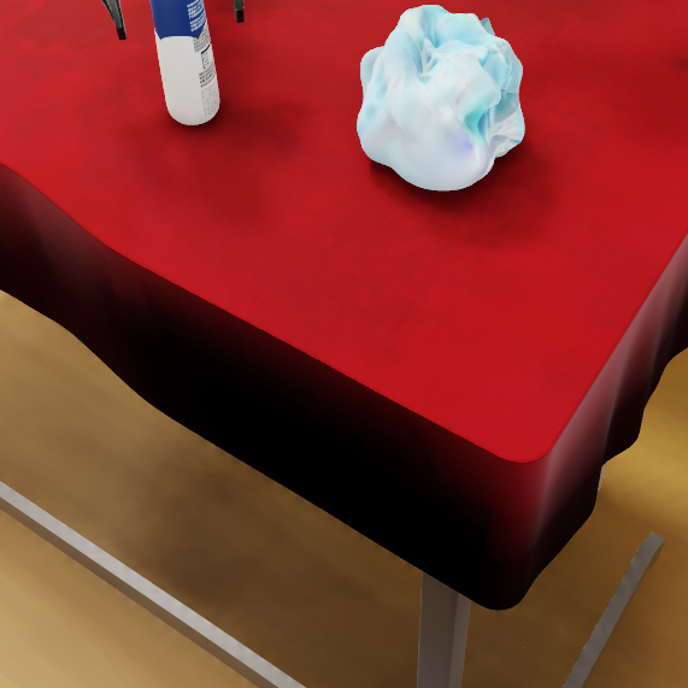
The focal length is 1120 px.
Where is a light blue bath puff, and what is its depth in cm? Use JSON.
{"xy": [447, 99], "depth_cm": 90.4}
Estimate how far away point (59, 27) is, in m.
1.175
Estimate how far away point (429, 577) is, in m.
1.071
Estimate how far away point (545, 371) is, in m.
0.832
